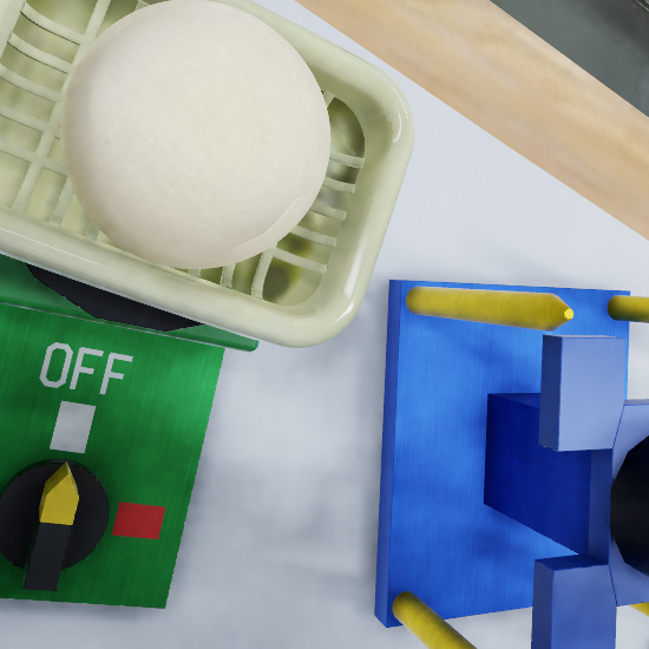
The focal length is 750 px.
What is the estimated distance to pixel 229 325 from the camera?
20.3cm

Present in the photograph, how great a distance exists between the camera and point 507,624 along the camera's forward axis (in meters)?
0.420

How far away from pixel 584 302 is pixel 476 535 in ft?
0.445

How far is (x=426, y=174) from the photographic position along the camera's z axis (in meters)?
0.383

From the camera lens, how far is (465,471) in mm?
386

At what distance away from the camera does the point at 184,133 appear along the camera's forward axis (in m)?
0.169

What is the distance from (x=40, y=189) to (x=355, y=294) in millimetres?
94

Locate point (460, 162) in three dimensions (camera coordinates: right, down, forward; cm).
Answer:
(7.2, -8.6, 38.9)

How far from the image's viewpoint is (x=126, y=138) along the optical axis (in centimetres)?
16.6

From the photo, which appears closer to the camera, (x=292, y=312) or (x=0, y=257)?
(x=292, y=312)

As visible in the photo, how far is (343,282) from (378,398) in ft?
0.579

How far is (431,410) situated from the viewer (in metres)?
0.377

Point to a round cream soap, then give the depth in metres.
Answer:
[217, 90], 0.170 metres

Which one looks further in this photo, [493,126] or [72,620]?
[493,126]

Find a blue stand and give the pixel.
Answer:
[465,388]

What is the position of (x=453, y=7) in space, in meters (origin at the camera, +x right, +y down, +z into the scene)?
(0.073, -0.179, 0.407)

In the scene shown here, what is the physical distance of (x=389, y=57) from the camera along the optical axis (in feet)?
1.295

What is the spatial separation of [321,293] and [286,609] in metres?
0.211

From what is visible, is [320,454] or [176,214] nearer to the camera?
[176,214]
